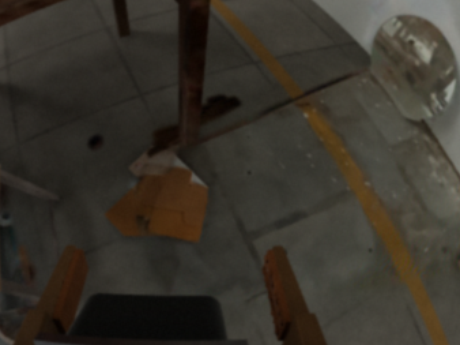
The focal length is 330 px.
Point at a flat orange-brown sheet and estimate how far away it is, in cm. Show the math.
Pixel: (166, 198)
Edges: (121, 198), (205, 205)
Span in pixels = sqrt((205 - 121)^2 + (205 - 198)^2) = 84 px
Physical span ≈ 30.0 cm
Distance from the camera = focal length * physical span / span in pixels = 330 * 30.0 / 84 = 117.9 cm
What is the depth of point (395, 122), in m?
1.339
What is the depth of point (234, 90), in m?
1.354
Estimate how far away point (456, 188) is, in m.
1.216
